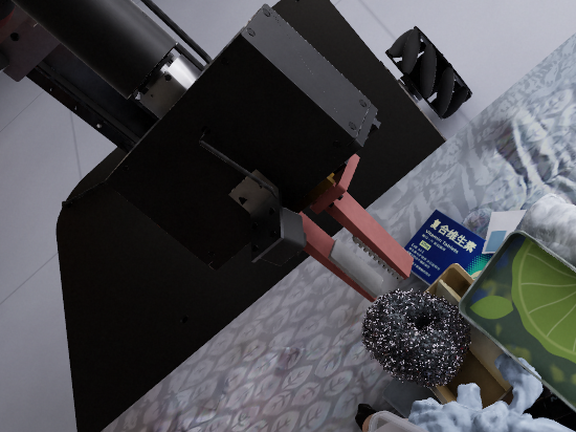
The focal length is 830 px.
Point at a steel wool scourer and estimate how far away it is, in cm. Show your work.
Position in the image: (432, 349)
Edges: (364, 320), (464, 353)
Size in pixels = sqrt((464 - 364)^2 + (353 - 320)^2) = 105 px
Real size ≈ 7.0 cm
Depth = focal length * real size / size in pixels = 830 * 7.0 / 105 = 55.3 cm
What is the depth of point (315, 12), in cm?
119.2
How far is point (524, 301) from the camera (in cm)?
53.4
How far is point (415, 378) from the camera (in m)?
0.547
